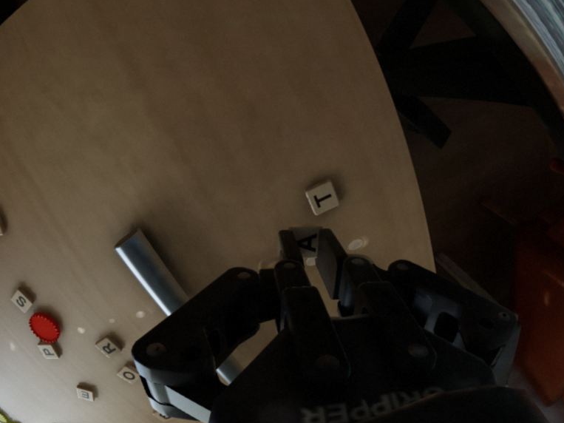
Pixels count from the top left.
Question: The spot at (381, 231) — depth?
A: 23 centimetres
B: 37 centimetres
Answer: A

Question: What's the depth of the spot at (298, 417) in this frame?
A: 4 centimetres
B: 6 centimetres
C: 3 centimetres
Answer: B

Question: If I'm looking through this camera, how far away is the spot at (5, 299)?
A: 20 centimetres
B: 13 centimetres
C: 45 centimetres
D: 30 centimetres
Answer: A

Question: checking depth order, the spot at (358, 288) or the spot at (415, 122) nearer the camera?
A: the spot at (415, 122)
B: the spot at (358, 288)
Answer: B

Question: Distance of the spot at (358, 288) relative to the spot at (5, 299)?
A: 58 centimetres
B: 29 centimetres
C: 15 centimetres
D: 115 centimetres
Answer: B

Question: Looking at this photo, what's the depth of the spot at (276, 286)?
A: 12 centimetres
B: 3 centimetres
C: 6 centimetres
Answer: A

Question: What's the distance from my viewpoint to the spot at (160, 99)?
A: 18 centimetres
B: 25 centimetres
Answer: A

